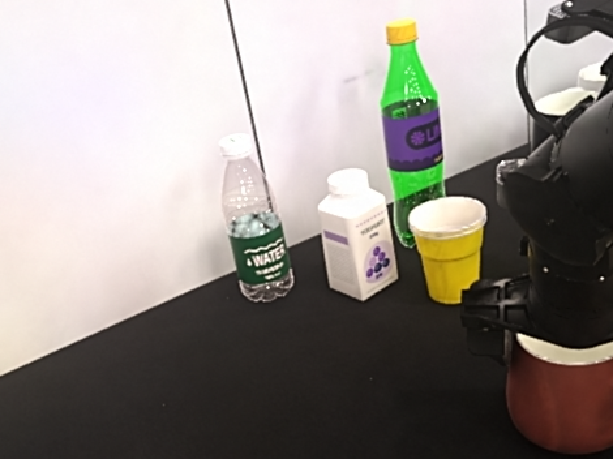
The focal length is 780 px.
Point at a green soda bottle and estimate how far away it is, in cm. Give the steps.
Pixel: (410, 142)
Opposite edges: (383, 135), (440, 128)
Size in the image = sqrt((440 - 383)**2 + (135 - 128)**2) = 57 px
Actual size ~ 6.0 cm
Depth = focal length * actual size / size in the image = 780 * 6.0 / 57 = 82.1 cm
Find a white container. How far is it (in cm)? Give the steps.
Pixel: (352, 228)
Opposite edges: (345, 169), (366, 298)
Size in the image = sqrt((366 - 345)**2 + (298 - 169)**2) = 131 px
Actual size ~ 13.5 cm
Depth = focal length * actual size / size in the image = 780 * 13.5 / 131 = 80.4 cm
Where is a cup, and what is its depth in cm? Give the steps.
Pixel: (454, 211)
Opposite edges: (408, 216), (485, 216)
Size in the image = 485 - 408 = 77 px
Actual size ~ 7.4 cm
Depth = focal length * actual size / size in the image = 780 * 7.4 / 77 = 75.0 cm
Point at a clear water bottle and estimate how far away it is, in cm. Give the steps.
Pixel: (269, 252)
Opposite edges: (232, 135), (271, 299)
Size in the image = sqrt((271 - 232)**2 + (299 - 135)**2) = 169 px
Actual size ~ 17.9 cm
Depth = focal length * actual size / size in the image = 780 * 17.9 / 169 = 82.6 cm
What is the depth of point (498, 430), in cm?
61.8
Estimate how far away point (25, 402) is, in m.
0.782
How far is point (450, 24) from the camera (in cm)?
95.2
